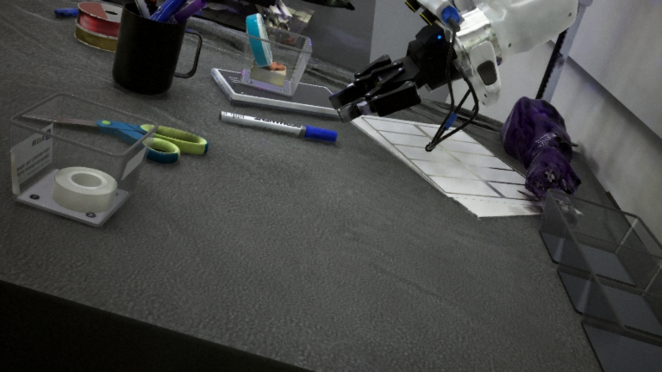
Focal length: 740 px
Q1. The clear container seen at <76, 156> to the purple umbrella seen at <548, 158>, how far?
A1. about 712 mm

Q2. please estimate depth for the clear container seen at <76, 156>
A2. about 606 mm

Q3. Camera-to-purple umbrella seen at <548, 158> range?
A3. about 1084 mm

